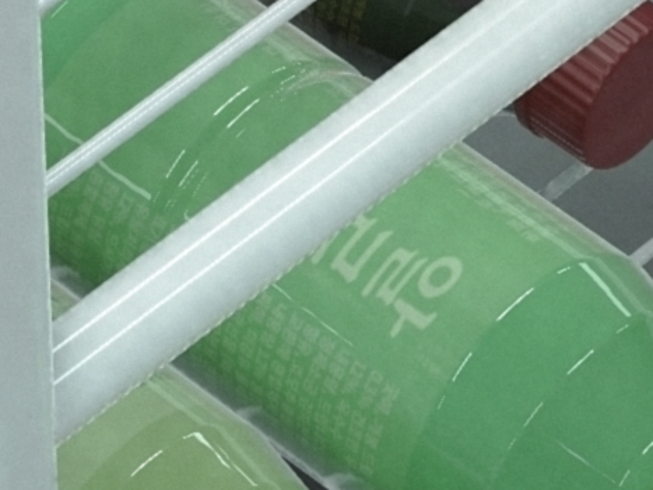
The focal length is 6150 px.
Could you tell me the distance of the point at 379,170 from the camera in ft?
2.477

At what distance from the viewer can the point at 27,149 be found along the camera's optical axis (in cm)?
68.6

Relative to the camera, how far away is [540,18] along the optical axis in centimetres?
77.0

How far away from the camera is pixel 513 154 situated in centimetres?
165.3

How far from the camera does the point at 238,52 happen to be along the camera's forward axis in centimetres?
77.4

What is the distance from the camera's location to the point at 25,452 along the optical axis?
72.0 cm

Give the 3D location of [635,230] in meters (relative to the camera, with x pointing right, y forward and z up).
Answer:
(0.082, 1.635, 0.004)

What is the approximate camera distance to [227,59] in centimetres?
77.3

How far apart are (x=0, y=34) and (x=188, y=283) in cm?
7.7

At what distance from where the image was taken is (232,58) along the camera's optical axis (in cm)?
77.4

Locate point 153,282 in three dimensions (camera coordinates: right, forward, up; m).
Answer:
(-0.021, 0.737, -0.004)

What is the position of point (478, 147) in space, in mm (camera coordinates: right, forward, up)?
(41, 1655, 26)

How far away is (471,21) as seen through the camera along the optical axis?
2.522 ft
